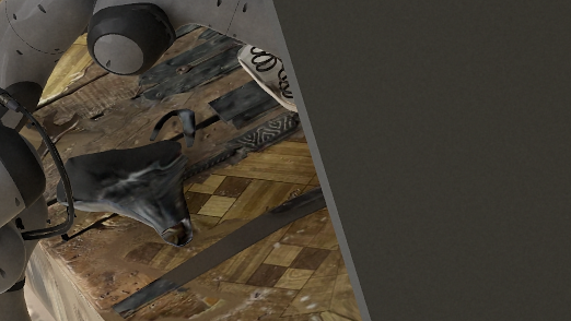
Question: Let me know the depth of the dark grey seat cover seen at (133, 189). In meters, please.
Answer: 4.30 meters

Question: The long dark flat strip seen at (309, 203) is how far from the camera? In meters, please.
Answer: 4.17 meters

Question: Find the distance between the spot at (383, 167) and the camera. In meters, please.
Answer: 3.06 meters

